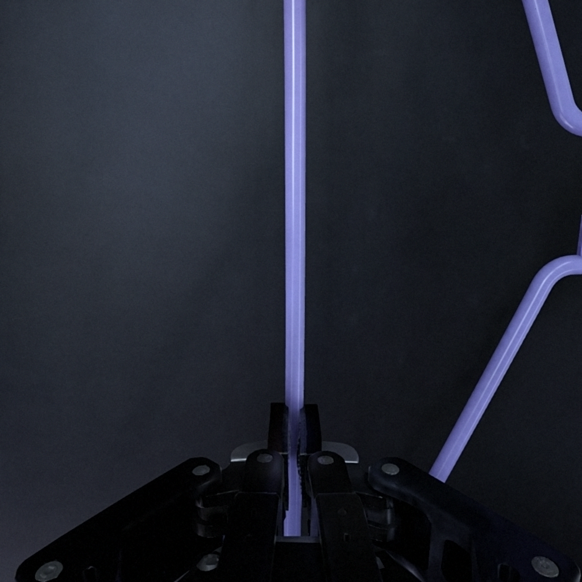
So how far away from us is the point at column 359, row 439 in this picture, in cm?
29.5cm.
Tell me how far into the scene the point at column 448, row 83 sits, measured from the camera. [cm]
24.0cm.
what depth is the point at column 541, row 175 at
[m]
0.251m.
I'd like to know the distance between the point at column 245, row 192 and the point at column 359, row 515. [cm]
17.1cm.
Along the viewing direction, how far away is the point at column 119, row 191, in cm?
25.7cm.
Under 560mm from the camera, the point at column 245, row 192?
Yes.
